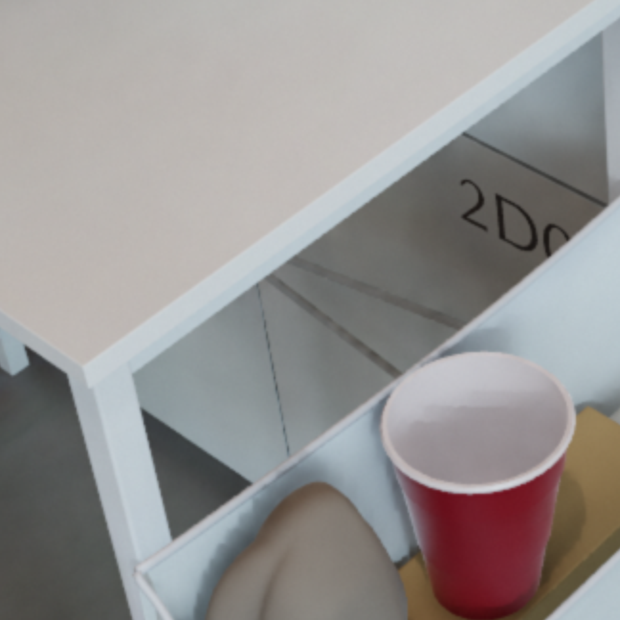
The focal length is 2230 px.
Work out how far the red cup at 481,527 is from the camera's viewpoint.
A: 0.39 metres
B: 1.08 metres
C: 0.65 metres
B: 1.08 metres

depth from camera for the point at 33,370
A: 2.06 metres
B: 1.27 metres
A: 2.06 metres

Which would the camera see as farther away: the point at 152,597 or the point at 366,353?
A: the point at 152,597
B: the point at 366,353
B: the point at 366,353

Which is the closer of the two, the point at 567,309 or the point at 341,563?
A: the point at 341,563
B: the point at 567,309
A: the point at 341,563

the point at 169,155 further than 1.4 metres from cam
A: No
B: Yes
A: No

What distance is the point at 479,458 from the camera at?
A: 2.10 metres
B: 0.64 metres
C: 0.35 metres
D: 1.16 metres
D: 1.16 metres

